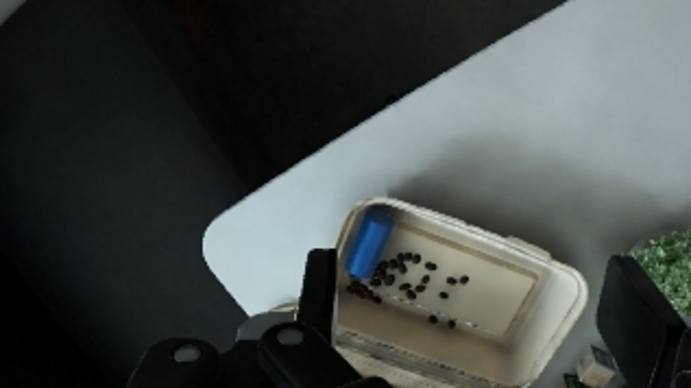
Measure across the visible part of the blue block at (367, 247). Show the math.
Real size ≈ 6.6 cm
Opposite edges: (357, 276), (382, 211)
Apparent size = sqrt((382 - 357)^2 + (276 - 211)^2) = 70 px
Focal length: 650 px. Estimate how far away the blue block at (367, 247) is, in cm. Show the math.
Distance = focal length * real size / apparent size = 650 * 6.6 / 70 = 61.3 cm
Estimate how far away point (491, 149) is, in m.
0.58
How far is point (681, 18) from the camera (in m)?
0.50
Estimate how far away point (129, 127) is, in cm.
86.9
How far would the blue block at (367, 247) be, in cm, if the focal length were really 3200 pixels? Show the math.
Distance = focal length * real size / apparent size = 3200 * 6.6 / 70 = 301.7 cm
